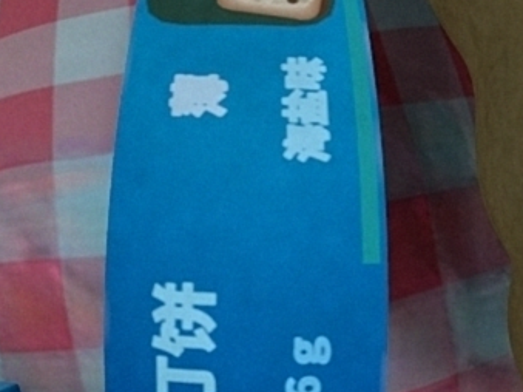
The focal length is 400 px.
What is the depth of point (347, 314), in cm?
6.8
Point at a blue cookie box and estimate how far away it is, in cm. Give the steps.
Pixel: (241, 121)
Opposite edges: (109, 195), (384, 195)
Size in the image = 384 - 109 = 275 px
True size ≈ 5.2 cm
Depth = focal length × true size / size in the image = 400 × 5.2 / 275 = 7.6 cm
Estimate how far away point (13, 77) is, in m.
0.133
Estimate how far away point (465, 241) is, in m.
0.117
